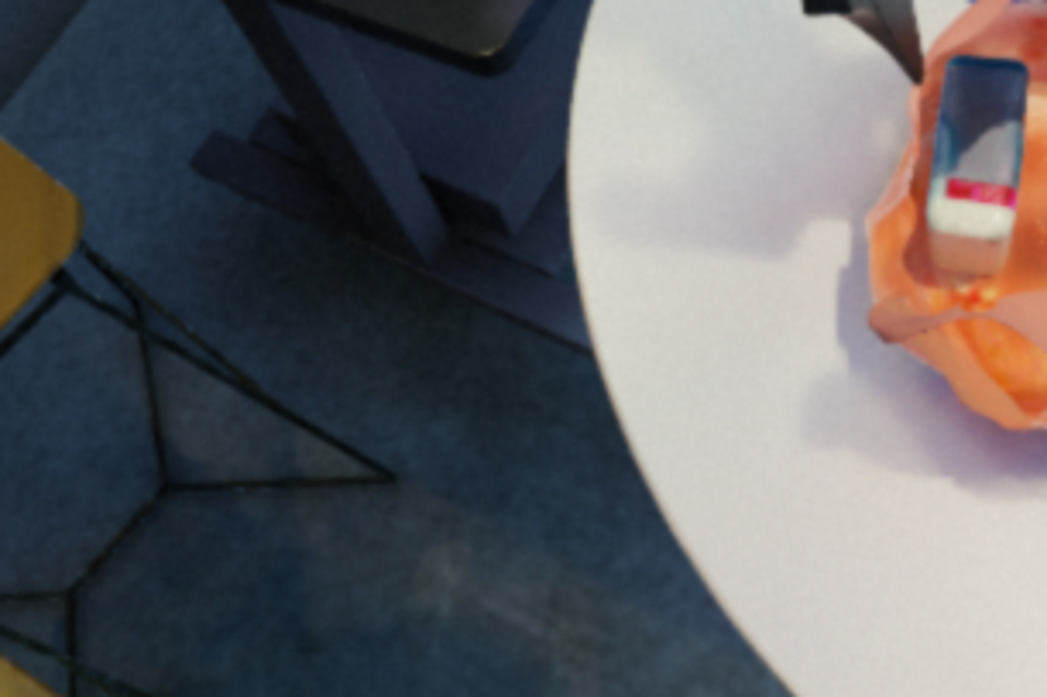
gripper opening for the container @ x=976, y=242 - 4.0 cm
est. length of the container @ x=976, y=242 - 10.4 cm
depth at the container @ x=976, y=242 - 70.7 cm
